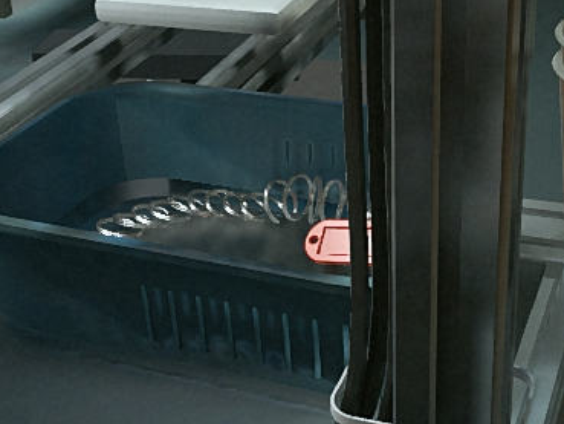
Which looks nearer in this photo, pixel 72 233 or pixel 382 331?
pixel 382 331

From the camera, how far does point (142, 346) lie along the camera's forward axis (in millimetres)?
481

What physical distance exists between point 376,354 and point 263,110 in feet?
0.802

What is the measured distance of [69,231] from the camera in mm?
458

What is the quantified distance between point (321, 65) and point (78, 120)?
107.6 cm

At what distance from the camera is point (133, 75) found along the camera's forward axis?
43.09 inches

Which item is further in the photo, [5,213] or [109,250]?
[5,213]

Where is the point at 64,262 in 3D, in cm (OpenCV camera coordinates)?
(-9.0, 2.1, 47.1)

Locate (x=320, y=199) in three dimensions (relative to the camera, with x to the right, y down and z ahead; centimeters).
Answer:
(2.0, -0.6, 58.0)

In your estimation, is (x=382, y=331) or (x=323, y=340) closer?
(x=382, y=331)

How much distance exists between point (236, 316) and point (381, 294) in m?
0.112

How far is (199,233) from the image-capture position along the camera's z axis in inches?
22.34

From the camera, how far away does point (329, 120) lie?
0.565 meters

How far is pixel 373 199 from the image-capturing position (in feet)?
1.101

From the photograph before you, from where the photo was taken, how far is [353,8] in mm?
301

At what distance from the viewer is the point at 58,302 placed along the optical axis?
486 mm

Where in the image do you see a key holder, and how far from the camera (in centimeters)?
[191,228], 57.2 centimeters

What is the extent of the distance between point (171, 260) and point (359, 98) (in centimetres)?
15.0
